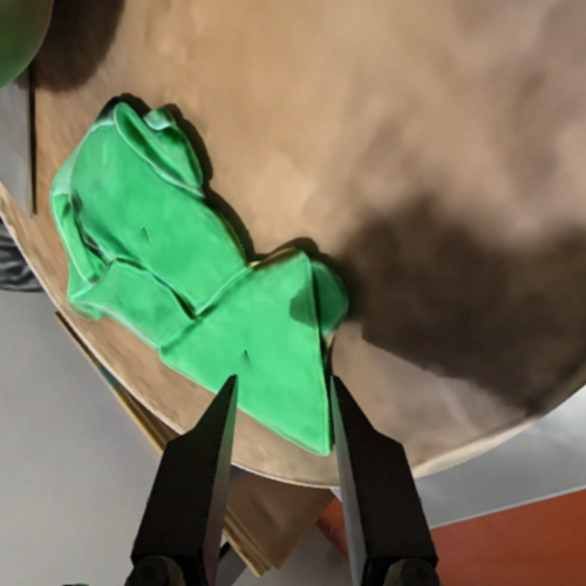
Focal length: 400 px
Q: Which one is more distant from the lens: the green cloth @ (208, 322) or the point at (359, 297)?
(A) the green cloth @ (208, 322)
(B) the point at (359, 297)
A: (A)
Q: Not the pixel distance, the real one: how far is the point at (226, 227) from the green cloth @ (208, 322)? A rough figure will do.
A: 2 in
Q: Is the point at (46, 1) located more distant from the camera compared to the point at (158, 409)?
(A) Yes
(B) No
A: (B)
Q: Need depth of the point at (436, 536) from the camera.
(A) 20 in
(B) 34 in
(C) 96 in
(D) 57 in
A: (D)
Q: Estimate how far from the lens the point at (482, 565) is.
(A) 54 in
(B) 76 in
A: (A)
